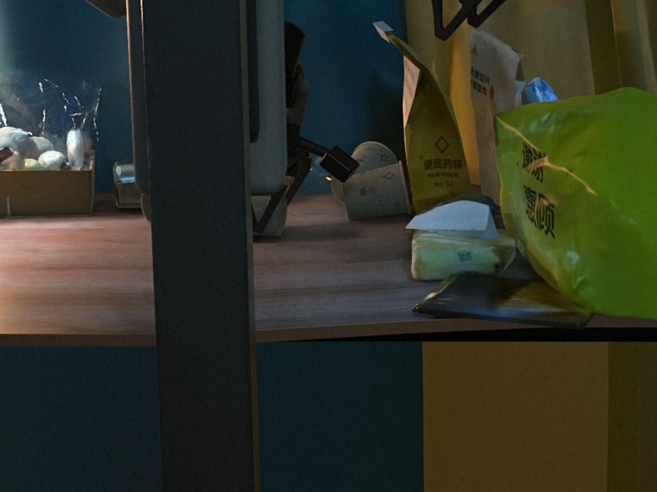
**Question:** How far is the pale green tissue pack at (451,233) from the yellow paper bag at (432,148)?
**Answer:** It comes to 0.20 m.

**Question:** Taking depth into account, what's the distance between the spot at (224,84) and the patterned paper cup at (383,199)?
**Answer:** About 0.68 m apart.

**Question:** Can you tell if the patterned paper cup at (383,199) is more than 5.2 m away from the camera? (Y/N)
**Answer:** N

